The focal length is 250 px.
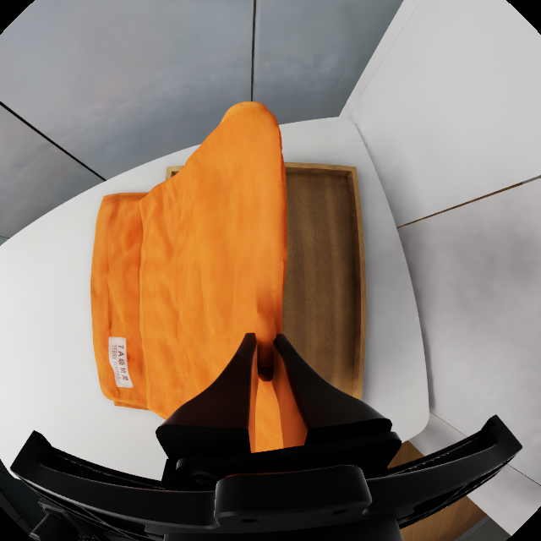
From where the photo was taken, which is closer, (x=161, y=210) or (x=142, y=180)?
(x=161, y=210)

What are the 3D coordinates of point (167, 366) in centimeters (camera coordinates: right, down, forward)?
(-12.7, 11.9, 27.2)

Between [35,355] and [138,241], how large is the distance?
0.32m

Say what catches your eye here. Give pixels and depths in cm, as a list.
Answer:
- wooden tray (361,265): 31.8 cm

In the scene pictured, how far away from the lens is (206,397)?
6.2 centimetres

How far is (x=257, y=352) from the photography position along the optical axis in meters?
0.10

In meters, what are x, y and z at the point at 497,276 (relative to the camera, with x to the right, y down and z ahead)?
(0.254, 0.007, 0.195)

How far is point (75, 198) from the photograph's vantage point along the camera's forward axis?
12.32 inches

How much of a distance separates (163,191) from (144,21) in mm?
239

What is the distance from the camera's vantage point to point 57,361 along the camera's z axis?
0.30 meters

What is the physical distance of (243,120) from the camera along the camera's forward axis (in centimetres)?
14.1

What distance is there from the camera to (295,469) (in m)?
0.04

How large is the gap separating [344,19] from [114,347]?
60.1cm

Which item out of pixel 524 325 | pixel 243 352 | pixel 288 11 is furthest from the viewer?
pixel 288 11

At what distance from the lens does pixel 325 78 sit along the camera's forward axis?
1.224ft

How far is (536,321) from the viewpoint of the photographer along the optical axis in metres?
0.14

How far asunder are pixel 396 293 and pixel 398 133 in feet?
0.79

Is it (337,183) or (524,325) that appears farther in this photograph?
(337,183)
